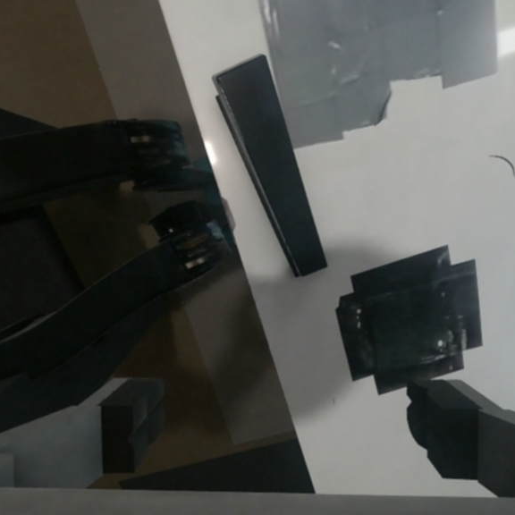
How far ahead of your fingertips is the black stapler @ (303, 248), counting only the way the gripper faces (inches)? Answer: Estimated 4.6 in.
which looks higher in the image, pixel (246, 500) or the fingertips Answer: The fingertips are higher in the image.
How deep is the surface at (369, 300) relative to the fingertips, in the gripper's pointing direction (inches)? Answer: I'd say 7.0 in.
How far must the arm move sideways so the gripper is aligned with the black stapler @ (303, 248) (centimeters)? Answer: That's 1.8 cm right.
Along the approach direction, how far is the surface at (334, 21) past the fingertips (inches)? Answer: 4.8 in or so.
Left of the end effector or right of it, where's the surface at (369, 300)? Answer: Going by the photo, right.
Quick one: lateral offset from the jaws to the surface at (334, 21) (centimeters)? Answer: 4.2 cm right, more or less.
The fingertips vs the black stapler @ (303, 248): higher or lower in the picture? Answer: The fingertips are lower in the picture.
